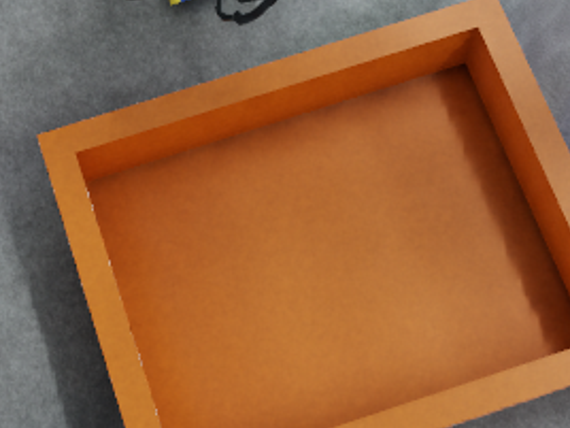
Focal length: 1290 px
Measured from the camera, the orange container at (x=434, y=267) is 93 cm away.
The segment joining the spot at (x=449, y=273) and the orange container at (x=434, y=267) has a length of 1 cm.
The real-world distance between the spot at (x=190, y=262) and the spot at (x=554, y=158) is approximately 26 cm.
